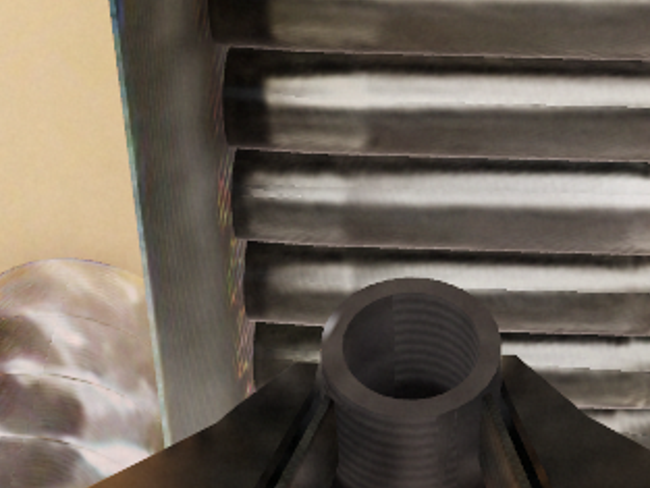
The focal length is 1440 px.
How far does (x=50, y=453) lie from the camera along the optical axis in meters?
0.333

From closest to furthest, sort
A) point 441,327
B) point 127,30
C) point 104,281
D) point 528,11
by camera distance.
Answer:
point 441,327 < point 127,30 < point 528,11 < point 104,281

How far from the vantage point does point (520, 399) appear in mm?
147

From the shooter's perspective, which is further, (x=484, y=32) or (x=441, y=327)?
(x=484, y=32)

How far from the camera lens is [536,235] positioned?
0.279 metres

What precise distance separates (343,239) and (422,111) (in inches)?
1.42

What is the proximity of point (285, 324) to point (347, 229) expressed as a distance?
0.141 feet

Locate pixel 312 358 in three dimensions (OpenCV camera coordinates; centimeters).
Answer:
(-0.3, 2.5, 31.5)

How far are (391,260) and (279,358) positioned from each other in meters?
0.037

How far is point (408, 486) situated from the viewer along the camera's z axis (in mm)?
155

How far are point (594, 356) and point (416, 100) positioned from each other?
3.18 inches

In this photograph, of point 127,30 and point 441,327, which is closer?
point 441,327

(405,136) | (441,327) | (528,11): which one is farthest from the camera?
(405,136)

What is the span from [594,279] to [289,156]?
67 mm

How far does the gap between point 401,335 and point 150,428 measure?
0.199m

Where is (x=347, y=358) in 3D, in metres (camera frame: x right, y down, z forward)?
(0.003, 0.013, 0.159)

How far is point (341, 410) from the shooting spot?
0.497 ft

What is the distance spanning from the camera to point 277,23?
0.250 meters

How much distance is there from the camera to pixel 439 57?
264 mm

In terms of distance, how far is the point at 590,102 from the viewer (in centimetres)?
25.8

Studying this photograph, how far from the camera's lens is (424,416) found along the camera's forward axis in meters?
0.147

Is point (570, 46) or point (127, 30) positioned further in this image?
point (570, 46)

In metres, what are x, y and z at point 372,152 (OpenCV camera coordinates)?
(0.009, -0.017, 0.271)
